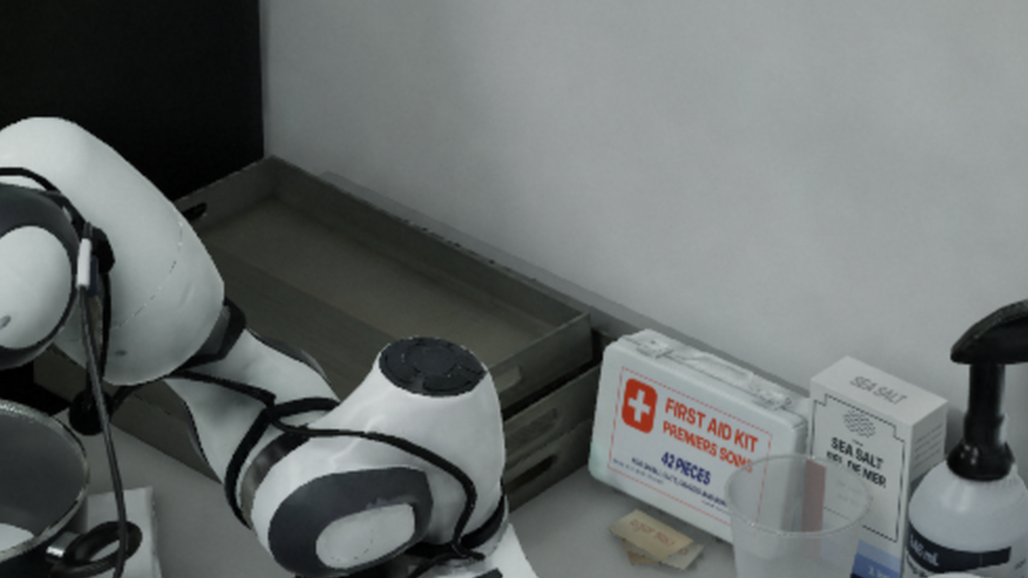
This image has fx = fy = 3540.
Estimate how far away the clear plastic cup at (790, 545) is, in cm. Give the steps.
True size ≈ 9.7 cm
Endpoints: (732, 545), (857, 545)
Size in pixels = 857 − 732 = 125 px
Depth = focal length × true size ÷ size in pixels = 3540 × 9.7 ÷ 125 = 274.7 cm
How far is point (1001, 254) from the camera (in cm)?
269.7
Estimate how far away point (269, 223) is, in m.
3.214
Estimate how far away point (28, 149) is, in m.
2.055
